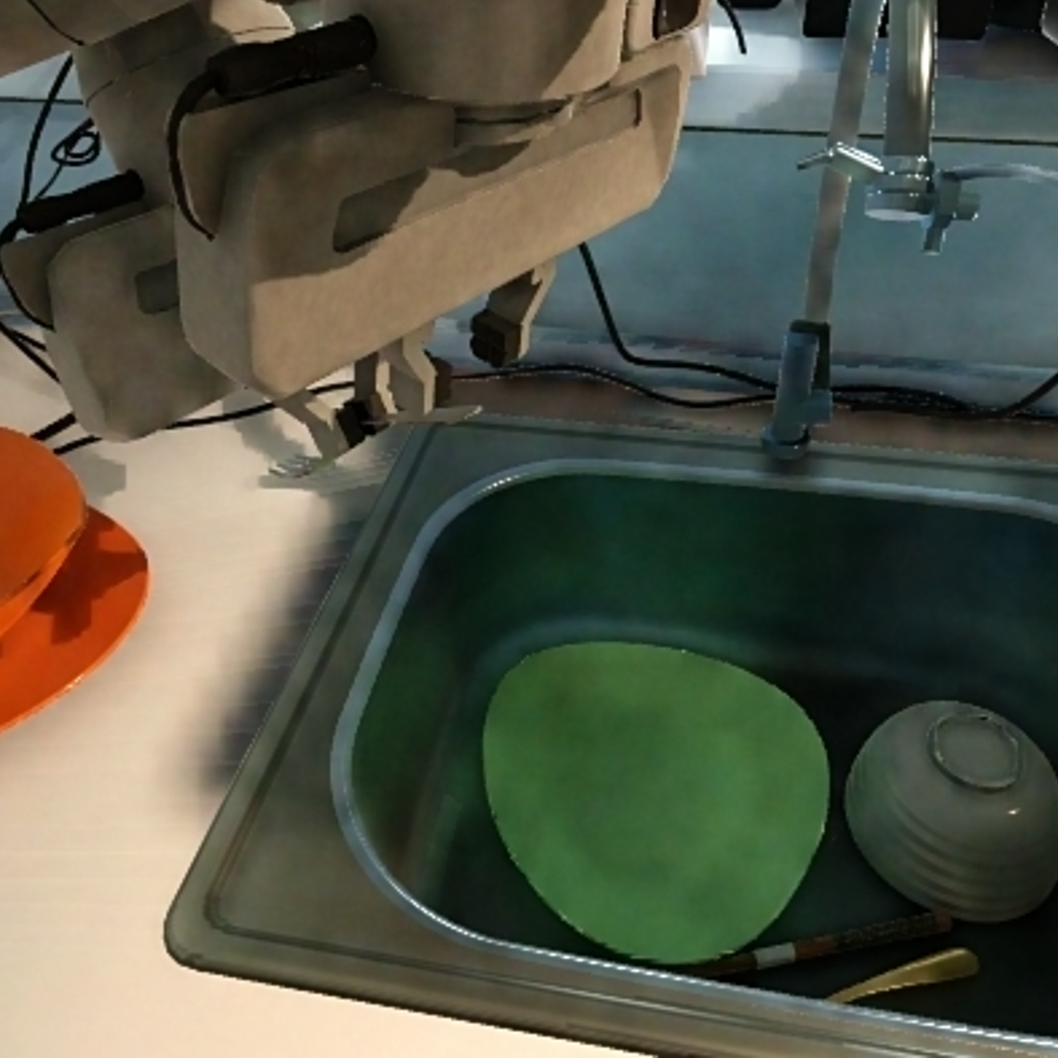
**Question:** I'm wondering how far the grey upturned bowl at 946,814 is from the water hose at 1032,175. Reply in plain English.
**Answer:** The distance separating the water hose at 1032,175 and the grey upturned bowl at 946,814 is roughly 378 mm.

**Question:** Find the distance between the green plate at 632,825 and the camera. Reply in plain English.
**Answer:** By my estimate, the green plate at 632,825 is 609 mm from the camera.

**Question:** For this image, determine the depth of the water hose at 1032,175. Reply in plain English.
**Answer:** The range from the camera to the water hose at 1032,175 is 389 mm.

